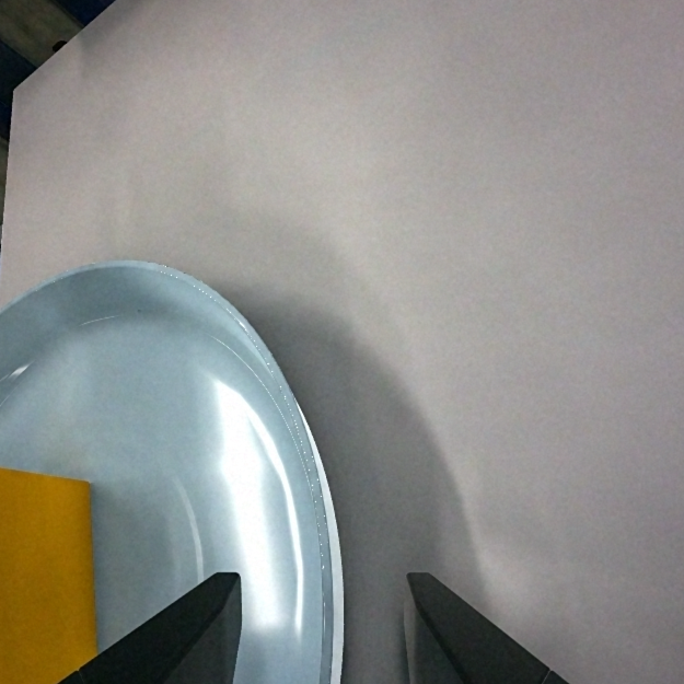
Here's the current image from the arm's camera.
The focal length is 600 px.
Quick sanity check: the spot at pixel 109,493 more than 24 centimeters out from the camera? nope
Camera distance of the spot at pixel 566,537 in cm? 10.9 centimeters
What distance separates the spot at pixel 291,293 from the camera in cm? 16.4 centimeters
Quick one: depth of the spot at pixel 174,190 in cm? 20.8 centimeters
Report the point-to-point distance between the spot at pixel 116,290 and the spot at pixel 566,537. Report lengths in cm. 13.6 centimeters
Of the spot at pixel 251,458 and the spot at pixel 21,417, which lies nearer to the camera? the spot at pixel 251,458
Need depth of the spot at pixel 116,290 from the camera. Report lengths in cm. 17.5 centimeters
